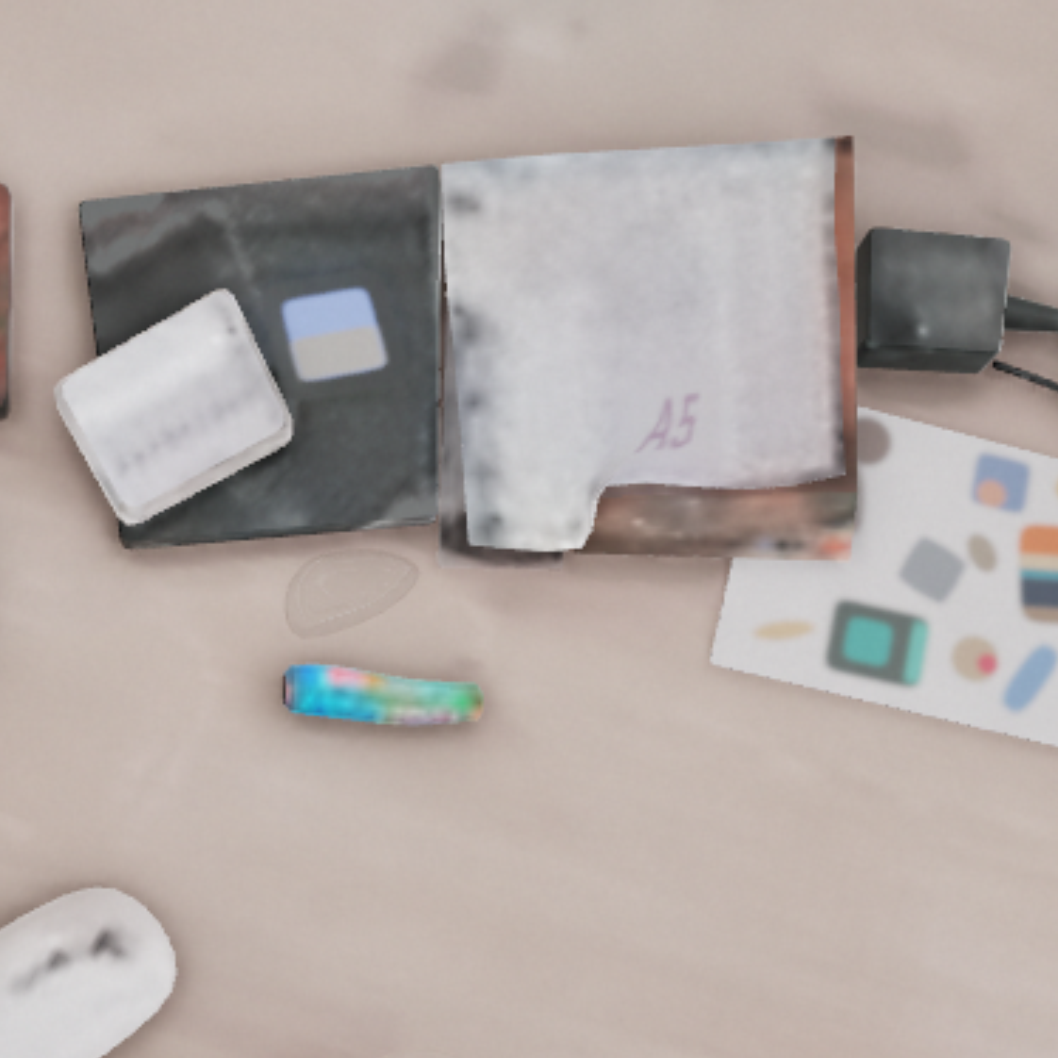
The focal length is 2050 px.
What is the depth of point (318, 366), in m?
0.978
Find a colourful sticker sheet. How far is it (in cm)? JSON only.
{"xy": [932, 584], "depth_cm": 100.7}
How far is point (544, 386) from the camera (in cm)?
98.5
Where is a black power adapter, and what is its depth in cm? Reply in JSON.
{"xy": [951, 281], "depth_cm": 101.7}
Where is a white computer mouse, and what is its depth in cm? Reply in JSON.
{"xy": [41, 1033], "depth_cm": 87.2}
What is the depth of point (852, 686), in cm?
99.0
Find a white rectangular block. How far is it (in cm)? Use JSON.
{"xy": [182, 428], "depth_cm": 94.1}
